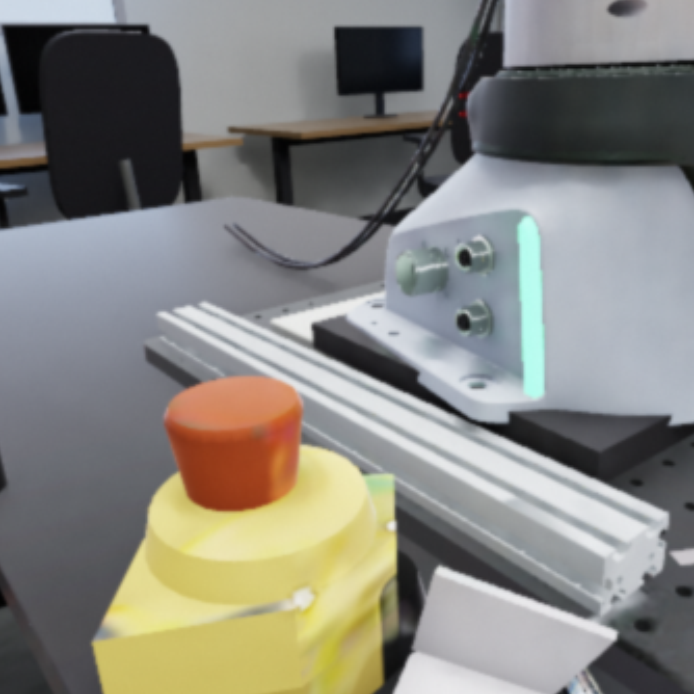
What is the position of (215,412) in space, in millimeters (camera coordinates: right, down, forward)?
(-37, 19, 206)

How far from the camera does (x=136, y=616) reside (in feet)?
0.63

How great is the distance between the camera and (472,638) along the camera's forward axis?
0.22m

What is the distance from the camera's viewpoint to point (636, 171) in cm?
27.4

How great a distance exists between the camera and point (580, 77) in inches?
10.54

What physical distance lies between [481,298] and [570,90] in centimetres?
9.9

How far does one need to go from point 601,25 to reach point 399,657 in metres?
0.23

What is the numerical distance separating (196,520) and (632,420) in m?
0.18

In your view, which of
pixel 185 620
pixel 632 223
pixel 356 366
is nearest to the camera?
pixel 185 620

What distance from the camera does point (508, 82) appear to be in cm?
29.6

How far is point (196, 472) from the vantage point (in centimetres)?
20.4

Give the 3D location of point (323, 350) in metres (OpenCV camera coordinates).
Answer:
(-0.014, 0.002, 0.420)

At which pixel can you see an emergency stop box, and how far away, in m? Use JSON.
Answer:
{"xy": [325, 614], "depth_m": 0.201}

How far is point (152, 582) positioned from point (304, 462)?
0.06 metres

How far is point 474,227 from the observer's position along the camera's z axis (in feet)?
1.06

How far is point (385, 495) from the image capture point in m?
0.24

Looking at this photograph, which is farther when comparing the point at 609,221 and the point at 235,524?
the point at 609,221

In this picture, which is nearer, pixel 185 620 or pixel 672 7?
pixel 185 620
